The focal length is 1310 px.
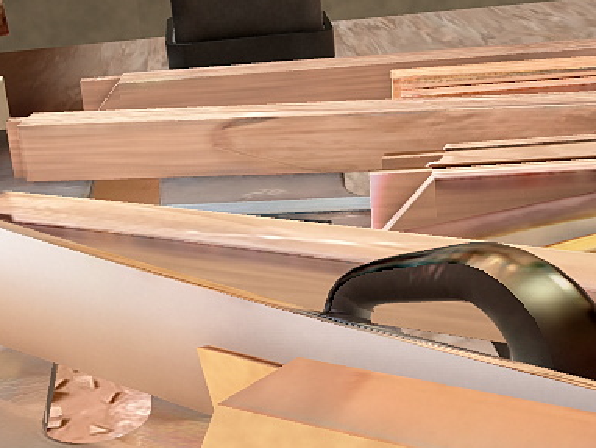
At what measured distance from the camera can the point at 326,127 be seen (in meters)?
0.76

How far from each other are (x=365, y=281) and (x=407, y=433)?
78 mm

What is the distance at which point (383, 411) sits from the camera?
1.287 ft

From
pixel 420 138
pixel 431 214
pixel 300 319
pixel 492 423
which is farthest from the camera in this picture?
pixel 420 138

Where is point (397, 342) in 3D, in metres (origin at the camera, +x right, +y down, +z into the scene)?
(0.032, 0.038, 0.420)

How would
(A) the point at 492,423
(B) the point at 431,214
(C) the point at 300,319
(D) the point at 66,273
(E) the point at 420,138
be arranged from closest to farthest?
(A) the point at 492,423 → (C) the point at 300,319 → (D) the point at 66,273 → (B) the point at 431,214 → (E) the point at 420,138

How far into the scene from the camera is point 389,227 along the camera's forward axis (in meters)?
0.64

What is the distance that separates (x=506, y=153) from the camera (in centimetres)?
66.0

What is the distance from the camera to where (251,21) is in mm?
1239

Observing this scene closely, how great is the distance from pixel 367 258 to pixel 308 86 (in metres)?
0.34

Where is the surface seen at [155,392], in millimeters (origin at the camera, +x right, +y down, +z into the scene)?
(-56, 66, 512)

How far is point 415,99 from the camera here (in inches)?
30.37

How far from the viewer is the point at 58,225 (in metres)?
0.63

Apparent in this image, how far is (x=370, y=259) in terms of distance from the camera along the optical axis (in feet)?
1.81

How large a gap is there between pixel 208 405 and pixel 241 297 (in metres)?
0.05

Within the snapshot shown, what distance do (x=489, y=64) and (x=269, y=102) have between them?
0.497 feet

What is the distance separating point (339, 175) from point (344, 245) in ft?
0.66

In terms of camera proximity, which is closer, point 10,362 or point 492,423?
point 492,423

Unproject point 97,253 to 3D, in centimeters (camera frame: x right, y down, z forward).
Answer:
(-8.0, 1.2, 52.5)

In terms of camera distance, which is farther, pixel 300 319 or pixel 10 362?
pixel 10 362

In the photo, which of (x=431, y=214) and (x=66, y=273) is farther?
(x=431, y=214)

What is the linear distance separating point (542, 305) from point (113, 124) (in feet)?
1.37

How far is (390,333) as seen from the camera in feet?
1.44
